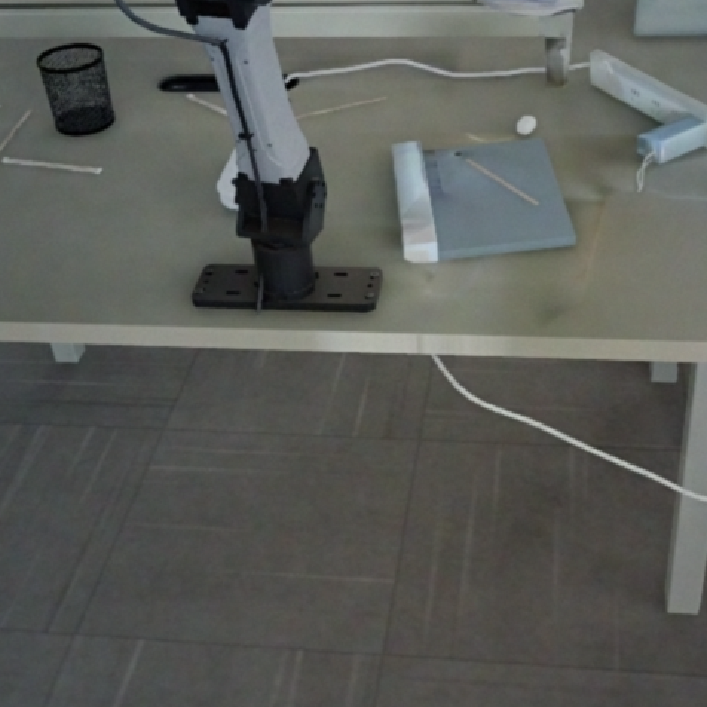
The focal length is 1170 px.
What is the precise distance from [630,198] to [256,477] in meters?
1.02

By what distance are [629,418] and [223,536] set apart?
0.79 metres

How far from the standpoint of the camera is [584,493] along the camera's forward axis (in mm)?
2049

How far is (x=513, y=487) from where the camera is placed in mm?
2076

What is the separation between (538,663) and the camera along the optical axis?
5.811 feet

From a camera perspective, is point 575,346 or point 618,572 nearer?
point 575,346

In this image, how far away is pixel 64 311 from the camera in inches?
50.18

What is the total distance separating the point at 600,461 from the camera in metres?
2.11

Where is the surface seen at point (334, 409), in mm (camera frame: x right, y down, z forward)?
(-36, 109, 2292)

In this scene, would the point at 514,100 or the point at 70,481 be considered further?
the point at 70,481

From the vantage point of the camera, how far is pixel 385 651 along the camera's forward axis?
1815mm

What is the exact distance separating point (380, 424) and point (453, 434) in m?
0.14

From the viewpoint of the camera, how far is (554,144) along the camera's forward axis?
149.0cm

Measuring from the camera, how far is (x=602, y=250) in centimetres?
128.6

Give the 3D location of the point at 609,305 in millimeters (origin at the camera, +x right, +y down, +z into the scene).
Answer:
(266, -50, 1202)

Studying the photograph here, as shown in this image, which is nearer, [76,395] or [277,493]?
[277,493]

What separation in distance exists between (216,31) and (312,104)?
2.001ft

